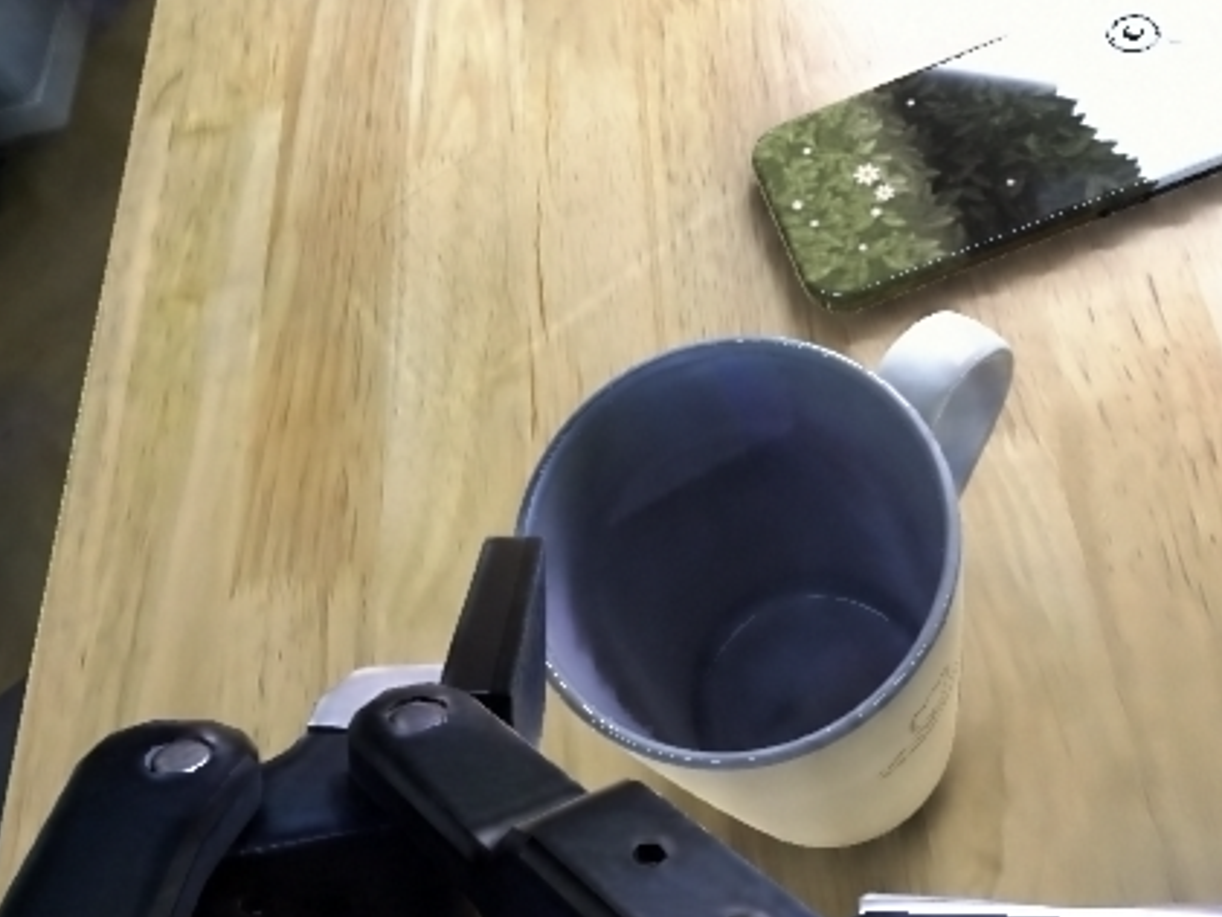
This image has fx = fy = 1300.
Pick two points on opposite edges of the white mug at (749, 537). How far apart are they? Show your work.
True size: about 8.8 cm
Endpoints: (706, 800), (782, 337)
Apparent size = sqrt((782 - 706)^2 + (800 - 337)^2) = 469 px
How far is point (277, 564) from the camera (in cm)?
41.4
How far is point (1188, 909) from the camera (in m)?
0.09
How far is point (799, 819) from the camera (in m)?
0.27
